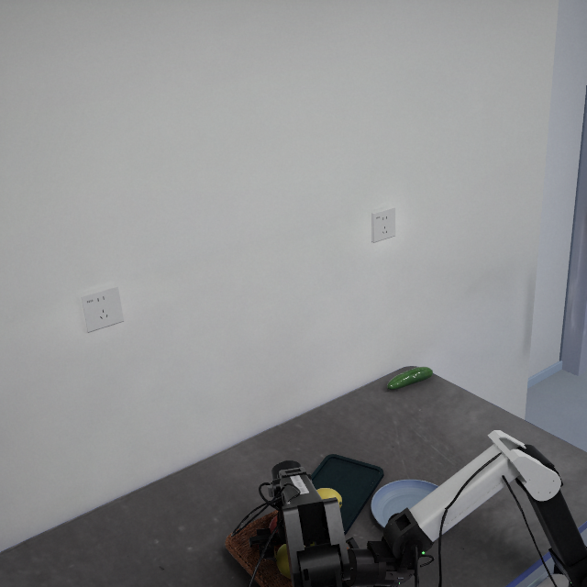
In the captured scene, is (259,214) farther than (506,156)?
No

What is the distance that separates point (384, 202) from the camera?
79.04 inches

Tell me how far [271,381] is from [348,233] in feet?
1.51

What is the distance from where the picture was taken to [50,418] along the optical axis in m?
1.57

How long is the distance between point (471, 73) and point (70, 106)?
1.21 meters

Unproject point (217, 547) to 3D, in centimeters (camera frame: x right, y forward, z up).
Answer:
(-16.9, 157.2, -56.6)

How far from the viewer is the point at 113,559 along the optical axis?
1551mm

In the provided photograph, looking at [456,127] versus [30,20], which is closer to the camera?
[30,20]

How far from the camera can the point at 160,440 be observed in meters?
1.77

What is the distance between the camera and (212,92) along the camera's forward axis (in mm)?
1586

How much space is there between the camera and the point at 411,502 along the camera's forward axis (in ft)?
5.49

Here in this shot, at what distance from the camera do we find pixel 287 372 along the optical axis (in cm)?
196.7

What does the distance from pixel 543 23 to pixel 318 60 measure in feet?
2.95

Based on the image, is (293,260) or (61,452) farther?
(293,260)

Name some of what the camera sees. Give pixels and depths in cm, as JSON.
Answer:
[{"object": "green vegetable", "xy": [396, 381], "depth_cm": 212.8}]

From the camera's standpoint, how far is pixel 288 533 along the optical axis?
1.04m

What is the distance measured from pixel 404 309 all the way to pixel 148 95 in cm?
106.3

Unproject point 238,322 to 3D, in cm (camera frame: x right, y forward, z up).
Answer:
(-14.1, 181.5, -7.4)
